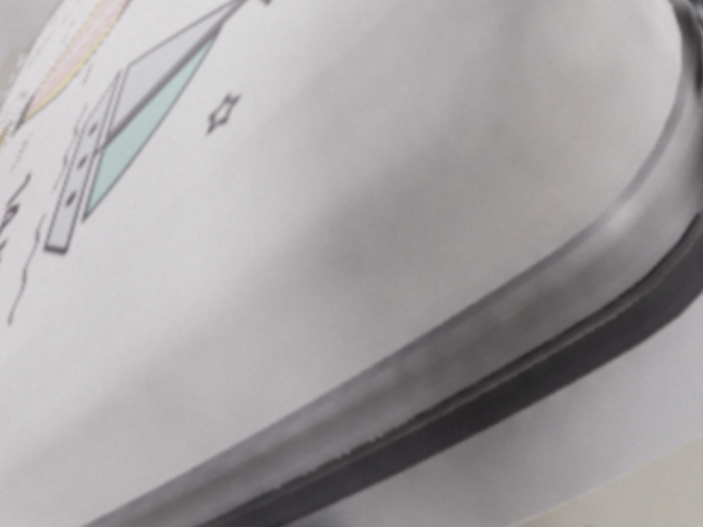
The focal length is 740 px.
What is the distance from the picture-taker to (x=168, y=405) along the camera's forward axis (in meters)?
0.108

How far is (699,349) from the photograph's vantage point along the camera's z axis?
11.1 centimetres

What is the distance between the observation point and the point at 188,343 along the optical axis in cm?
9.8

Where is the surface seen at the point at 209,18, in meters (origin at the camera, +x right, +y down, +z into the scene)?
(-0.026, -0.046, 0.132)

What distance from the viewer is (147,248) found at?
3.84 inches

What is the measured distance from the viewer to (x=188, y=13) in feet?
0.481

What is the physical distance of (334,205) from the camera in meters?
0.084

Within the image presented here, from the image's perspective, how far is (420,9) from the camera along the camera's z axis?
77 millimetres

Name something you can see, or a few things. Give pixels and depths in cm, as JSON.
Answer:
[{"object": "hard suitcase", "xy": [87, 409], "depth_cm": 10.9}]

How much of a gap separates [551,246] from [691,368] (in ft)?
0.146

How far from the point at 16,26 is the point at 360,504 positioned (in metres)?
0.570

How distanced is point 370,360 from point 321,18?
47mm

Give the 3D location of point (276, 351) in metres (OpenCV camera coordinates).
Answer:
(-0.010, 0.012, 0.100)

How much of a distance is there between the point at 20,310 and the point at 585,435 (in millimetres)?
105

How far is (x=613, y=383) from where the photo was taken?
0.373 feet
